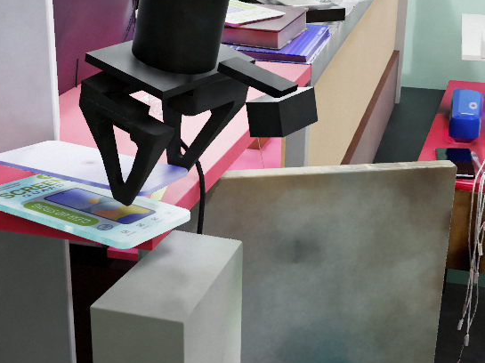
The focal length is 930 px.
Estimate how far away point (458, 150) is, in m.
2.094
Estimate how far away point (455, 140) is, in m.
2.164
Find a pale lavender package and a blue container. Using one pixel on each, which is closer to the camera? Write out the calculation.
Pale lavender package: pixel (64, 158), depth ≈ 71.1 cm
Blue container: pixel (466, 125), depth ≈ 213.7 cm
Comparison: 71.1 < 213.7
Closer: pale lavender package
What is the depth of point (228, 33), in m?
1.144
